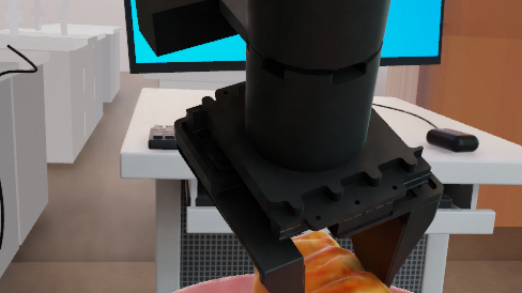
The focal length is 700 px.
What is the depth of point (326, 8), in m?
0.247
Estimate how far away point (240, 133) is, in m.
0.325
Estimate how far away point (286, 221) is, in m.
0.298
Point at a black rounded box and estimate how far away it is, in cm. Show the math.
Location: (457, 140)
Opposite edges: (426, 133), (478, 147)
Apparent size = √((478 − 426)² + (147 − 133)²) = 54 px
True size ≈ 10.0 cm
Depth = focal length × true size / apparent size = 700 × 10.0 / 54 = 129.6 cm
